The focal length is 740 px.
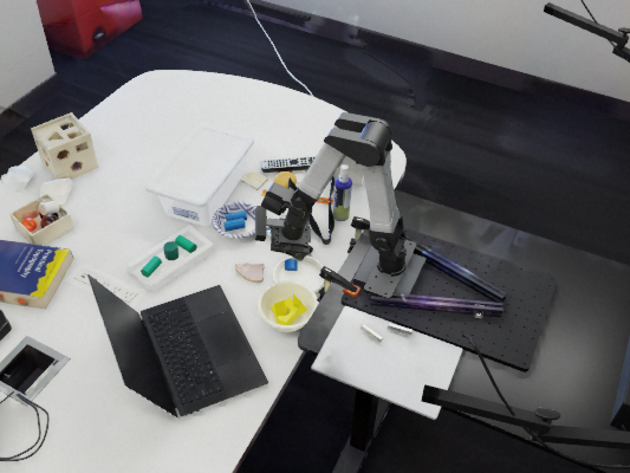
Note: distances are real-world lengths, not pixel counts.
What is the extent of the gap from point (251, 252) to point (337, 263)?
0.814 ft

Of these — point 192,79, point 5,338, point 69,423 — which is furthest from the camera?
point 192,79

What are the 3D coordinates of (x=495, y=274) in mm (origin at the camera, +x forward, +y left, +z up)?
(1859, -449, -95)

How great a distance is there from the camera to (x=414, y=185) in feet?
11.296

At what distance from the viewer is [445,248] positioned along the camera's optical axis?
6.294ft

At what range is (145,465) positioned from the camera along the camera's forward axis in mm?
1657

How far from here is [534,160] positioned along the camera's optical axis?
3581 millimetres

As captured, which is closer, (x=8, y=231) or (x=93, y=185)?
(x=8, y=231)

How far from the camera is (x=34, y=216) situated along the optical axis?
218.4 cm

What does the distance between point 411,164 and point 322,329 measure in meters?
1.932

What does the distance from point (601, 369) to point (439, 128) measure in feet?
7.268

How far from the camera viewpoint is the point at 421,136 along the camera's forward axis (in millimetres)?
3692

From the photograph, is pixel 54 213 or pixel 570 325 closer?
pixel 570 325

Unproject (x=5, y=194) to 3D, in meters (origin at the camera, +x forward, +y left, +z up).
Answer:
(2.261, 0.956, 0.130)

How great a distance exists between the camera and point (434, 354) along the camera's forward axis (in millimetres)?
1695

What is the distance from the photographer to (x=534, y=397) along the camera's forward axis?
5.359 feet

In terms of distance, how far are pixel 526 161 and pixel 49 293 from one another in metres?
2.413
